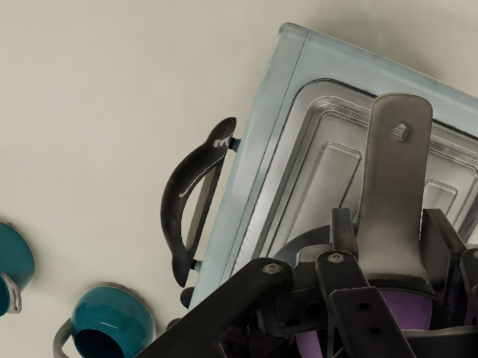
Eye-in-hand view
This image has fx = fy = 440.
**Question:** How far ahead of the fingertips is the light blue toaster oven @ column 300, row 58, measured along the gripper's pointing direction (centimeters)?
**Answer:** 10 cm

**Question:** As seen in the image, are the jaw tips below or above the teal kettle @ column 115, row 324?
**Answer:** above

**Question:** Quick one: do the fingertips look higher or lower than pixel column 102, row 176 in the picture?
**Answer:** lower

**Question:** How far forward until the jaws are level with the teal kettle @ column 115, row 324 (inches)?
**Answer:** 9 in

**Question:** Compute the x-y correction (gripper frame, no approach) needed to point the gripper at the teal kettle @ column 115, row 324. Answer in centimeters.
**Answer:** left by 27 cm, then down by 26 cm

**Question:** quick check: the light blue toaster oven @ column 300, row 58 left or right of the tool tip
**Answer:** left

